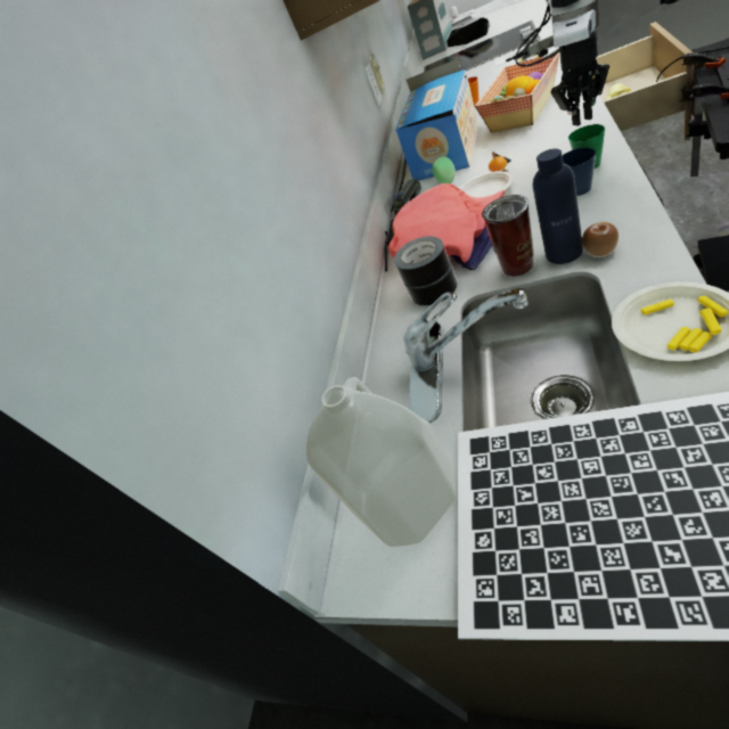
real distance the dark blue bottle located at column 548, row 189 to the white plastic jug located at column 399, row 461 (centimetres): 59.2
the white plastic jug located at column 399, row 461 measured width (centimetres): 14.6
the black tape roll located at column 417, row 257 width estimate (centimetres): 10.9
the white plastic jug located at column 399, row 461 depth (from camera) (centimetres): 57.8
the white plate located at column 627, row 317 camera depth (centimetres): 79.9
